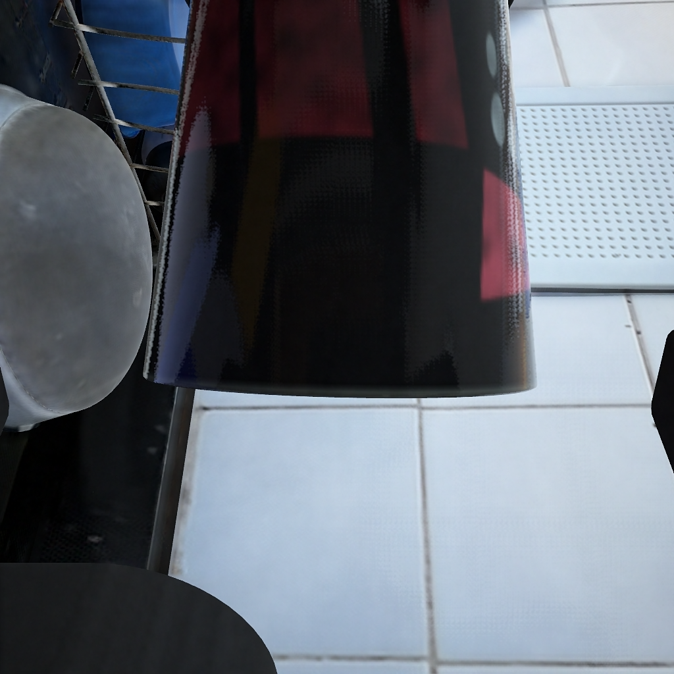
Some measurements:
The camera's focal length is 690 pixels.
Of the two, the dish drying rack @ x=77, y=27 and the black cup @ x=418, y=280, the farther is the dish drying rack.
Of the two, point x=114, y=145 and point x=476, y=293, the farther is point x=114, y=145.
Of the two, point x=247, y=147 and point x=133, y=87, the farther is point x=133, y=87.
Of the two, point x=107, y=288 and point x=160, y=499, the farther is point x=160, y=499.
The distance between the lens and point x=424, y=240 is 4.6 in.
